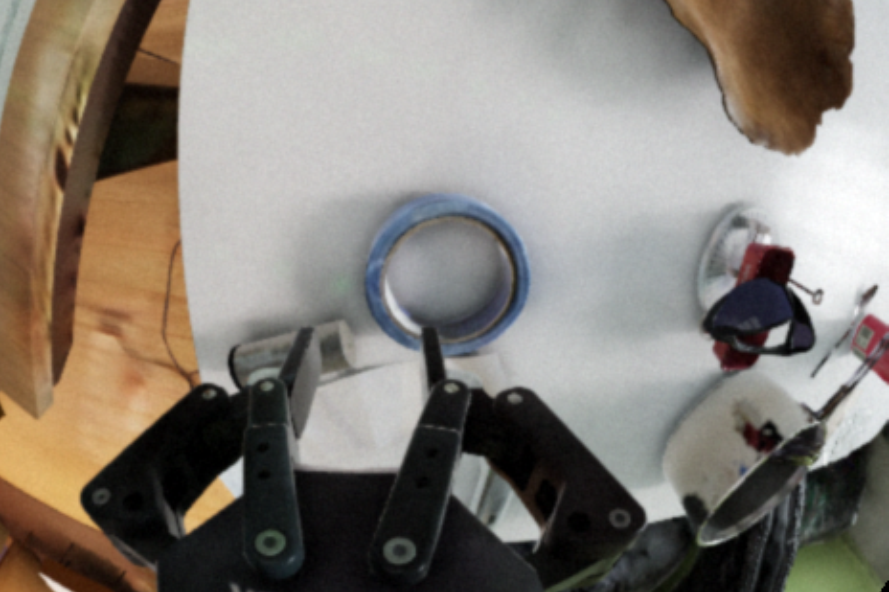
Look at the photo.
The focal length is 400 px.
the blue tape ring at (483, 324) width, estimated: 0.09 m
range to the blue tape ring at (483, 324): 0.24 m
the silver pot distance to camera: 0.23 m
